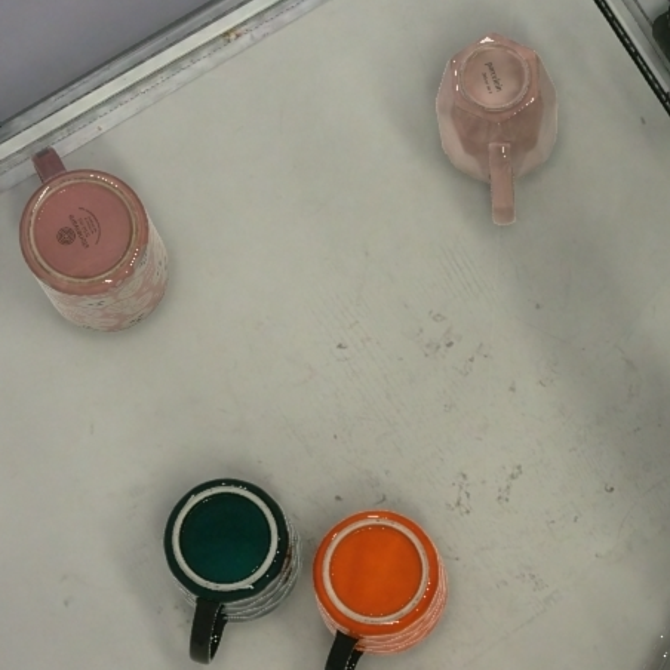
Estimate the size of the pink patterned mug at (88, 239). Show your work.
Physical size ≈ 13.6 cm
Opposite edges: (32, 156), (142, 320)
Size in pixels = √((142 − 32)² + (320 − 156)²) = 197 px
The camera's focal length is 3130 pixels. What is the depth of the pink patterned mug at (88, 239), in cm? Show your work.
Distance = focal length × physical size ÷ size in pixels = 3130 × 13.6 ÷ 197 = 216.1 cm
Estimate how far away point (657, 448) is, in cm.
215.9
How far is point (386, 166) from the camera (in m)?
2.208
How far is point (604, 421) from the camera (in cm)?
216.4
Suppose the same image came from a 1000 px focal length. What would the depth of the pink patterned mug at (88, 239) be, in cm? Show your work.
Distance = focal length × physical size ÷ size in pixels = 1000 × 13.6 ÷ 197 = 69.0 cm
